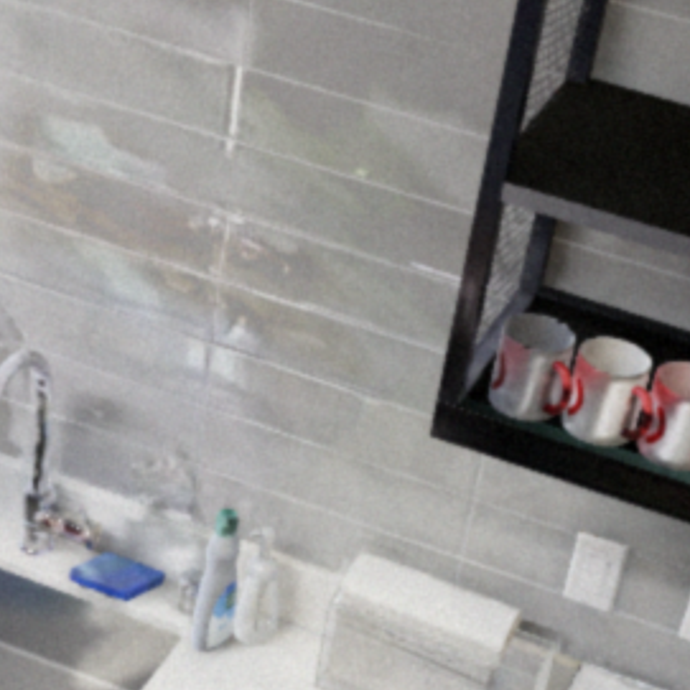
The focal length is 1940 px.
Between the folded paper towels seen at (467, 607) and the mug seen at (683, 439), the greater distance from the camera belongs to the folded paper towels.
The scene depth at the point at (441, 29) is 2.35 m.
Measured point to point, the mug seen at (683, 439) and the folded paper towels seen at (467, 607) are 0.60 m apart.
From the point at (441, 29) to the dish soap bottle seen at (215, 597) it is 0.86 m.
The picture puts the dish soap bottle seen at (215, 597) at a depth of 2.70 m.
